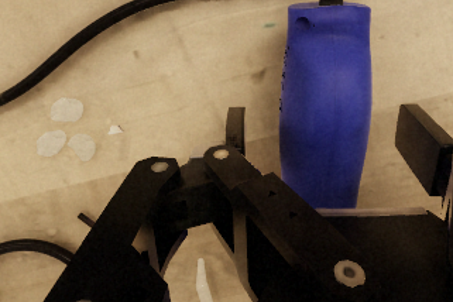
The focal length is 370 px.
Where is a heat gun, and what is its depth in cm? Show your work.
Position in the image: (336, 85)
Opposite edges: (282, 76), (372, 76)
Span in pixels = 372 - 282 = 90 px
Real span: about 3.4 cm
Distance from the camera = focal length * real span / span in pixels = 370 * 3.4 / 90 = 14.0 cm
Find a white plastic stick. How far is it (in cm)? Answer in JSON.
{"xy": [205, 291], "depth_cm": 21.1}
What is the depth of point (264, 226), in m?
0.083
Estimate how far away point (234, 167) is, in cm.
10.9
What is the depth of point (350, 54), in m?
0.131
